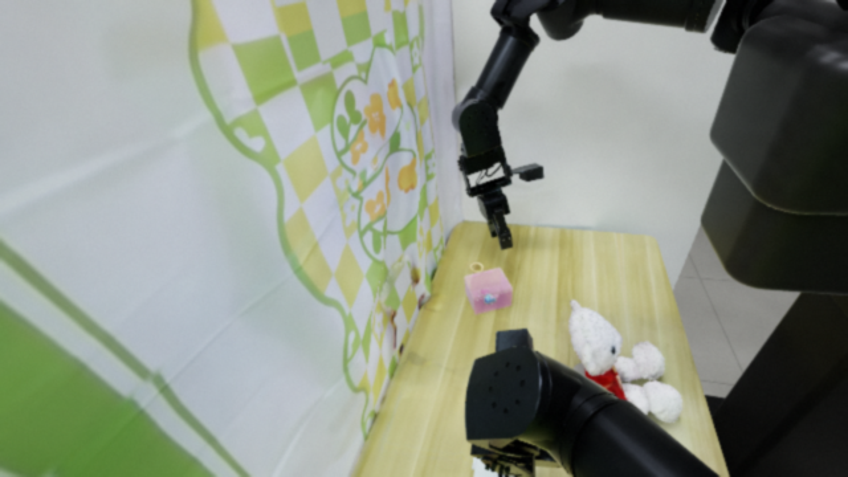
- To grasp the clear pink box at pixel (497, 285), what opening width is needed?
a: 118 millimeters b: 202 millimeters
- a
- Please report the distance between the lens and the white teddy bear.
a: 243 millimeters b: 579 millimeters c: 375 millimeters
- b
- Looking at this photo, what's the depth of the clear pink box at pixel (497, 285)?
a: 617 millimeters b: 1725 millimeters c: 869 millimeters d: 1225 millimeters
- c
